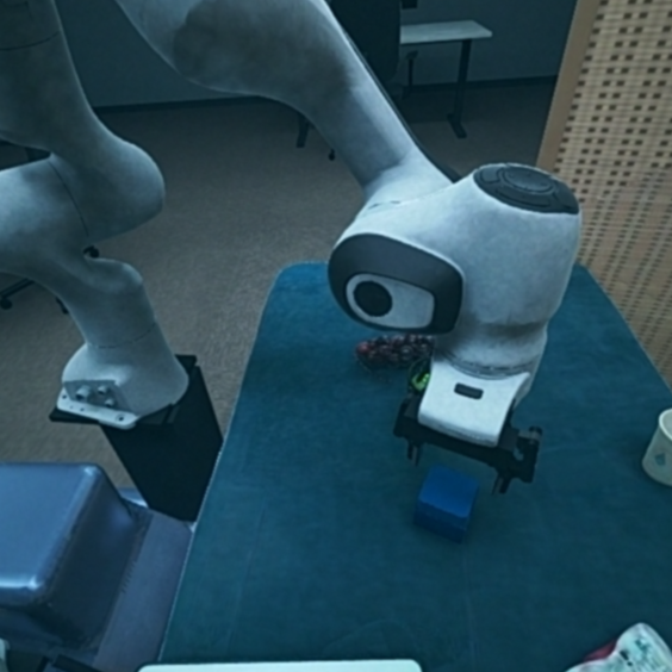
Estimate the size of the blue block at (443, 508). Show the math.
Actual size ≈ 8.4 cm
Opposite edges: (435, 533), (456, 470)
Size in pixels = √((456 − 435)² + (533 − 470)²) = 66 px
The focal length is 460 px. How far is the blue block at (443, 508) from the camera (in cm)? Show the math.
Depth = focal length × actual size / size in pixels = 460 × 8.4 / 66 = 58.5 cm
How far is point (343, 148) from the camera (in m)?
0.41
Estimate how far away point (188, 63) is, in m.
0.30
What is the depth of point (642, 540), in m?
0.55
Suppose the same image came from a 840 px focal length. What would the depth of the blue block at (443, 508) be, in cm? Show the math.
Depth = focal length × actual size / size in pixels = 840 × 8.4 / 66 = 106.9 cm
